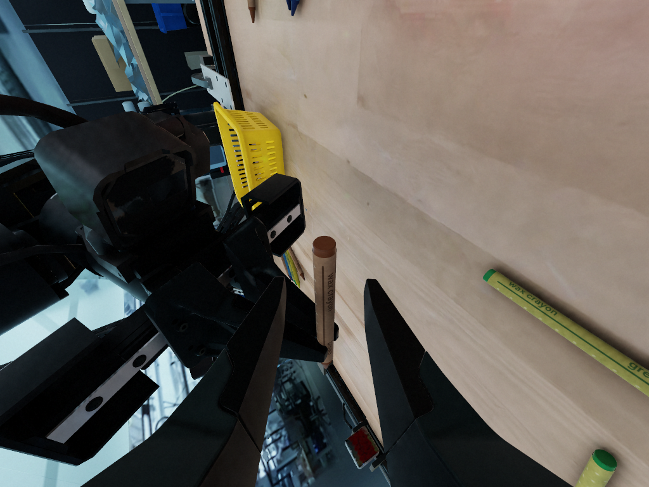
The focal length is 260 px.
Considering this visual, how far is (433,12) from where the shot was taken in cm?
12.5

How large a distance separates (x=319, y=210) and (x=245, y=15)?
24.4 cm

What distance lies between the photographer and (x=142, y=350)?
0.121 m

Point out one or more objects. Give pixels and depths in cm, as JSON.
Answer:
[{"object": "yellow basket", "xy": [263, 129], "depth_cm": 32.8}, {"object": "yellow-green crayon", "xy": [635, 374], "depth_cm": 10.0}, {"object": "brown crayon", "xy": [321, 249], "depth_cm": 8.2}]

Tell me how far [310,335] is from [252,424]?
0.055 meters

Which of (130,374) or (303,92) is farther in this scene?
(303,92)

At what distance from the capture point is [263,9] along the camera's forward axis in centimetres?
26.7

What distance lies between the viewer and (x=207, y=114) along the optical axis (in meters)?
0.445

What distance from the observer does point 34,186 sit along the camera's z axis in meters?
0.194

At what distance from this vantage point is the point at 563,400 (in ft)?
0.447

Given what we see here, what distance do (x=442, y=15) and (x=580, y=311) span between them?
0.147 m

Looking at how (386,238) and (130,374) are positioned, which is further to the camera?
(386,238)

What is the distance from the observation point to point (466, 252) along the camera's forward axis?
0.156 m

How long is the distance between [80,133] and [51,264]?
10.3 cm

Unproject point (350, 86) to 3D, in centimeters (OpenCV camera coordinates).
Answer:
(1.9, -11.6, 19.4)

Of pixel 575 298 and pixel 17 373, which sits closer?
pixel 17 373

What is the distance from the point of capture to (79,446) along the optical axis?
4.59 inches

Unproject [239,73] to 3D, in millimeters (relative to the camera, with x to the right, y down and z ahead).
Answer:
(-128, -258, 400)
